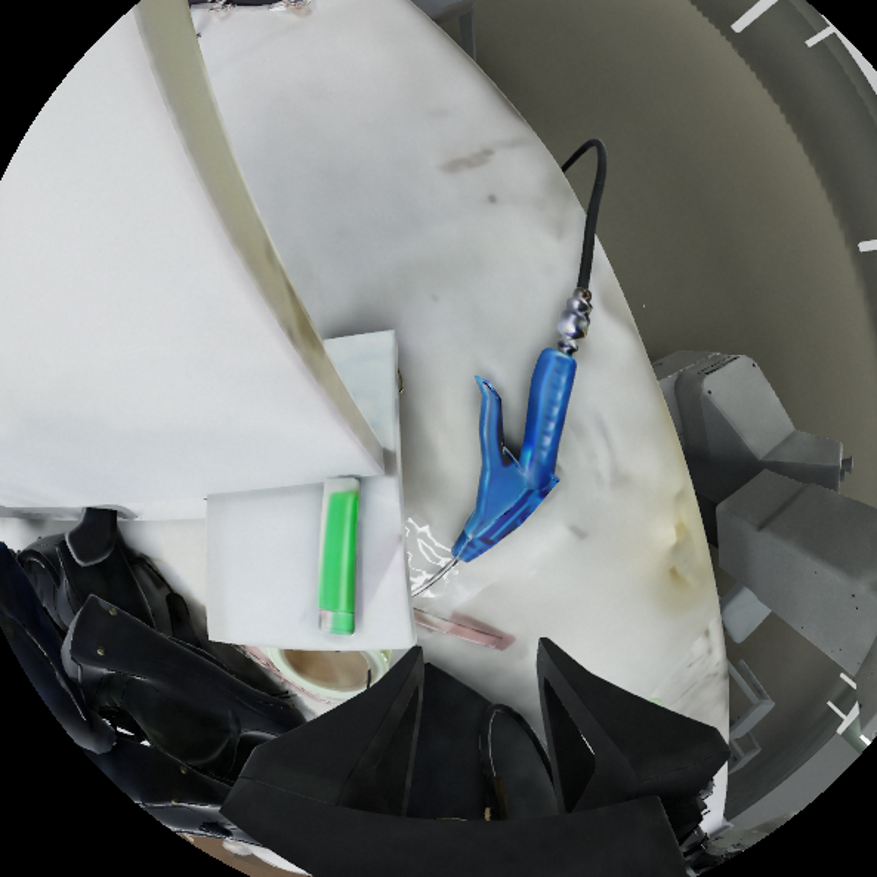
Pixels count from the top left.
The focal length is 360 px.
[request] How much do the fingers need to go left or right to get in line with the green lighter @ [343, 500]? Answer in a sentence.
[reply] Seen from the wrist camera, the green lighter @ [343, 500] is offset from the fingertips by 7.3 centimetres left.
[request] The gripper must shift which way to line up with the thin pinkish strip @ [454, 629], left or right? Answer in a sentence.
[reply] With respect to the fingers, the thin pinkish strip @ [454, 629] is located on the left.
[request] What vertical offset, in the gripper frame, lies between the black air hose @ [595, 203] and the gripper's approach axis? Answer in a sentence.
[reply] The vertical component of the black air hose @ [595, 203]'s offset from the gripper axis, in the wrist image, is 23.7 centimetres up.
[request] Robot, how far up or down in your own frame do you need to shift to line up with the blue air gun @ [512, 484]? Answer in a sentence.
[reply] Seen from the wrist camera, the blue air gun @ [512, 484] sits off the gripper axis vertically, at 1.5 centimetres up.
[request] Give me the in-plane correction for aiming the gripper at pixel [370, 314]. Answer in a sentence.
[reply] In its own frame, the gripper should go toward pixel [370, 314] by 7.9 centimetres left and 14.1 centimetres up.
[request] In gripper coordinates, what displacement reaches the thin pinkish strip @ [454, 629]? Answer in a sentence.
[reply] Measured from the fingertips in the tool frame, the thin pinkish strip @ [454, 629] lies 2.0 centimetres left, 14.0 centimetres down and 17.9 centimetres forward.
